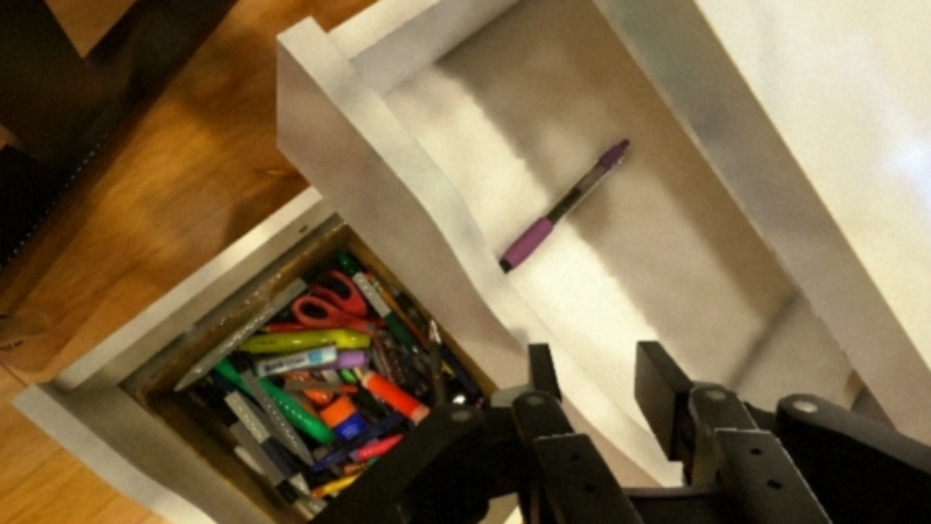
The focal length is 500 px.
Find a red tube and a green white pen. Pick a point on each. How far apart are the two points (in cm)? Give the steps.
Red tube: at (389, 394), depth ~ 44.4 cm
Green white pen: at (399, 327), depth ~ 45.1 cm
Difference across the image ~ 6.0 cm
Depth difference = 45.1 - 44.4 = 0.7 cm
Straight-line distance = sqrt(difference across the image**2 + depth difference**2) = sqrt(6.0**2 + 0.7**2) = 6.0 cm
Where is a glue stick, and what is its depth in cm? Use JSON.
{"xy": [340, 412], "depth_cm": 43.2}
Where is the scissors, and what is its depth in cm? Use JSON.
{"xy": [356, 299], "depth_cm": 44.5}
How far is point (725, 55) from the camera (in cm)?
18.4
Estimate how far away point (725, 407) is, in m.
0.117
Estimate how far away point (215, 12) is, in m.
0.667
